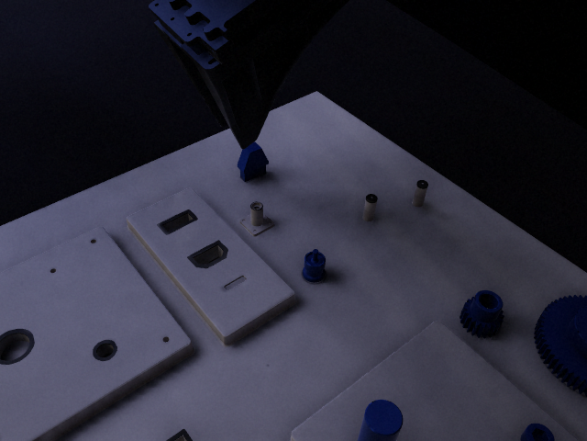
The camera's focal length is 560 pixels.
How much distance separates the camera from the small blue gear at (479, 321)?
313 mm
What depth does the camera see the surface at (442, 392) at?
277 mm
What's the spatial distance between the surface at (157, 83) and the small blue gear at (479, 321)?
351 mm
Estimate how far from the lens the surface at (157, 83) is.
507 mm
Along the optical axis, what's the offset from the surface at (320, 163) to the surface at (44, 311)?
-114 mm
